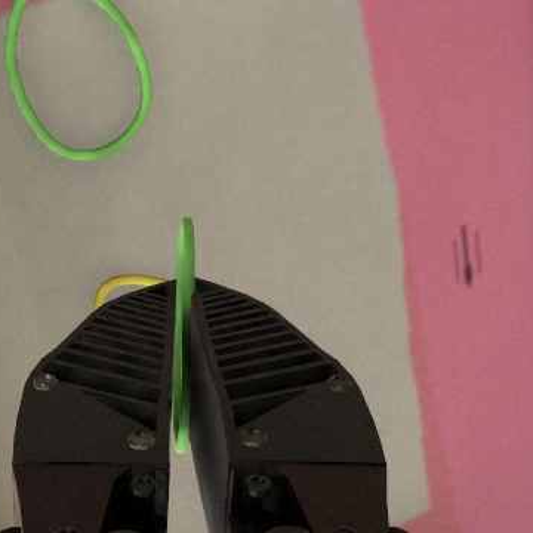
Compared with the jaws, the yellow rubber band at 101,296 is off to the left.
Along the gripper's pointing direction, the green rubber band at 139,120 lies ahead of the fingertips by 3 inches.
As shown by the wrist cam, the gripper reaches the green rubber band at 139,120 in aim by moving up.
The forward distance from the fingertips along the gripper's pointing direction to the yellow rubber band at 101,296 is 3 inches.
